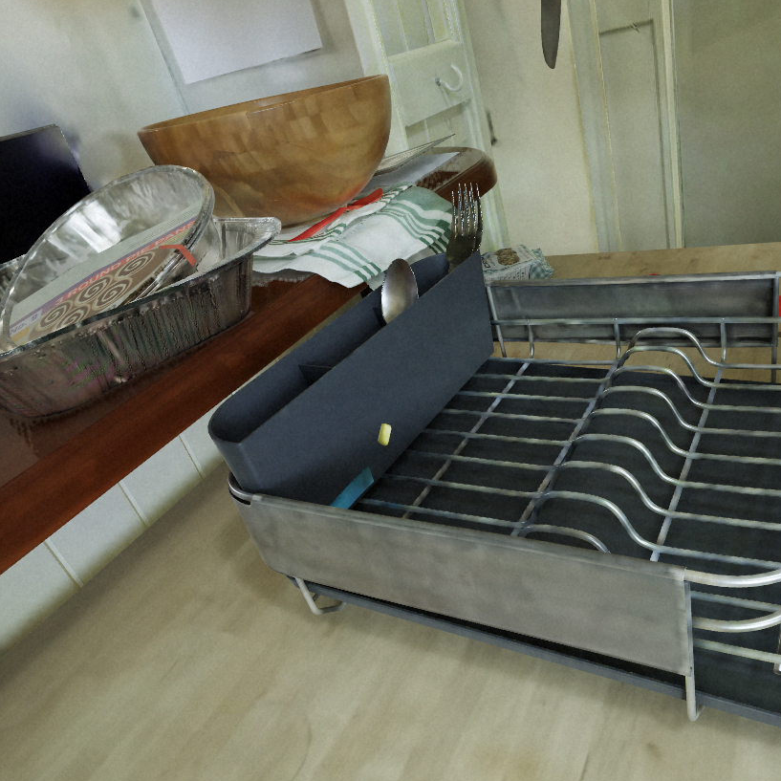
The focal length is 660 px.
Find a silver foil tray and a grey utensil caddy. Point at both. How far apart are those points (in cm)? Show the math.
Silver foil tray: pixel (32, 385), depth ~ 42.9 cm
Grey utensil caddy: pixel (298, 405), depth ~ 41.4 cm
Difference across the image ~ 17.7 cm
Depth difference = 42.9 - 41.4 = 1.5 cm
Straight-line distance = sqrt(difference across the image**2 + depth difference**2) = sqrt(17.7**2 + 1.5**2) = 17.8 cm
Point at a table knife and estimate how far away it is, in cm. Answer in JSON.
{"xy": [549, 52], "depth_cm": 57.7}
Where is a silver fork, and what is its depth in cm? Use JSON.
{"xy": [465, 244], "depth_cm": 58.8}
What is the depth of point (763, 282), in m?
0.509
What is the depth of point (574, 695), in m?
0.376
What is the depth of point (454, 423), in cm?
58.2
